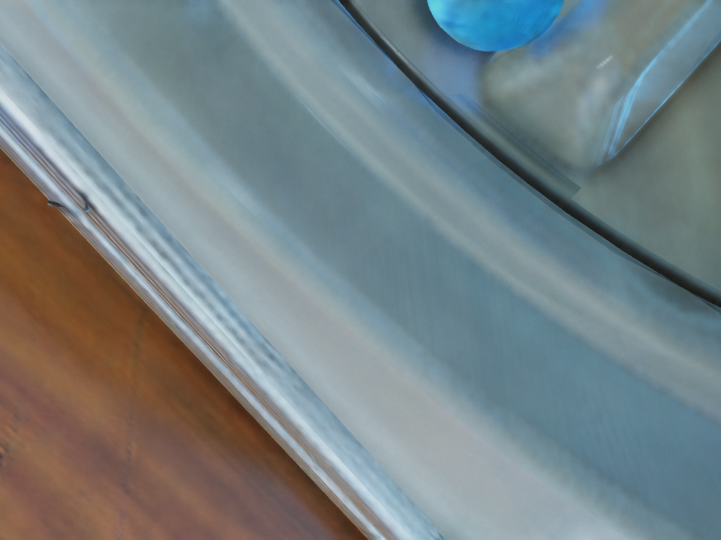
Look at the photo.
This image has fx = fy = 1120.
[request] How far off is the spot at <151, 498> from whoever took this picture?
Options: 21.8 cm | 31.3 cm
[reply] 31.3 cm
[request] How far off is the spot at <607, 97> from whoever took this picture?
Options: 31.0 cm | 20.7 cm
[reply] 20.7 cm
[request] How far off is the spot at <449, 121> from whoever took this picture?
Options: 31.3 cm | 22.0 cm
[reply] 22.0 cm
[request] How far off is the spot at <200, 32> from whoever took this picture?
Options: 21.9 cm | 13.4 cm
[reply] 21.9 cm
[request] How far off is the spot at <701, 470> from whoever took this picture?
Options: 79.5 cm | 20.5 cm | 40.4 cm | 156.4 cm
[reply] 20.5 cm
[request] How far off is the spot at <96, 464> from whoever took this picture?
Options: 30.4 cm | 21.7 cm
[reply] 30.4 cm
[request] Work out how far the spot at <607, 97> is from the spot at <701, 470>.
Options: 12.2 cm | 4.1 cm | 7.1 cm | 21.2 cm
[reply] 7.1 cm
